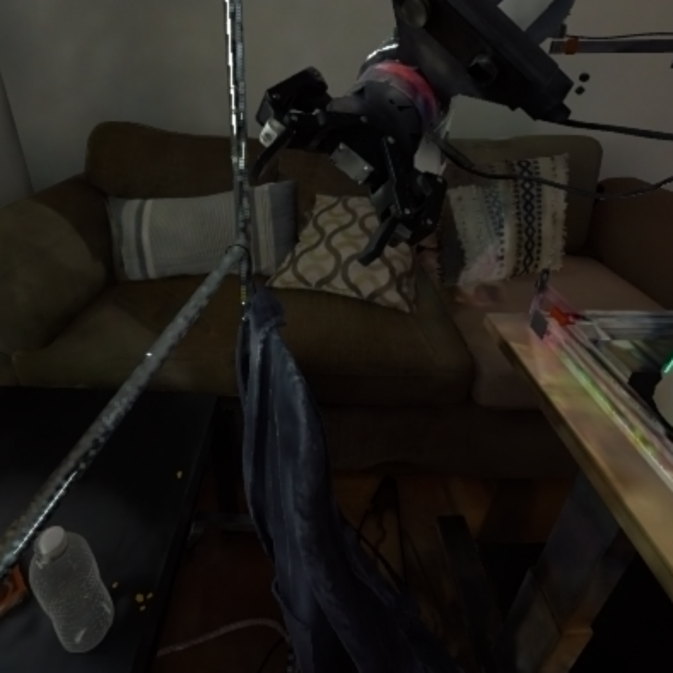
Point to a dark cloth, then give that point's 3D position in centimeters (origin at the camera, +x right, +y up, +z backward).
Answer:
(323, 595), at (-2.2, -31.4, -60.7)

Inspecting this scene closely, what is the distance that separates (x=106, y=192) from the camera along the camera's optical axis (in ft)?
4.458

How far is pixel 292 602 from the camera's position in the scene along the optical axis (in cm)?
73.4

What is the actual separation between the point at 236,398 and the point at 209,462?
0.283 metres

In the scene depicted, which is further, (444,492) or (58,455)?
(444,492)

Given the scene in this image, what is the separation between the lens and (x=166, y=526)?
0.722 m

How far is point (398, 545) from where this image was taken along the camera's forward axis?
1.212 metres

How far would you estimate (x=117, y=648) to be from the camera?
60.4 centimetres

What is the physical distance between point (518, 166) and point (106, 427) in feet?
4.730

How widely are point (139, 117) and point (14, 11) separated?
54.8 cm

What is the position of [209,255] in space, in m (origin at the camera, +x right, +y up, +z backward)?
(-0.440, 0.295, -1.332)

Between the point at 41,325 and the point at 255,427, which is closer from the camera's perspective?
the point at 255,427

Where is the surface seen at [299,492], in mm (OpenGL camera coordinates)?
(-50, -180, -557)

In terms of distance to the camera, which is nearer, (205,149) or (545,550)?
(545,550)

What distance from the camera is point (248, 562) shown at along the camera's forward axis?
3.774 feet

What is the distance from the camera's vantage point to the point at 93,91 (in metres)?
1.431

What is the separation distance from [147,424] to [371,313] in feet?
2.034

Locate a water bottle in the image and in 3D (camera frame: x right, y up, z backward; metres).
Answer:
[72,596], at (-0.305, -0.282, -0.524)

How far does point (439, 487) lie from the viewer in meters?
1.350
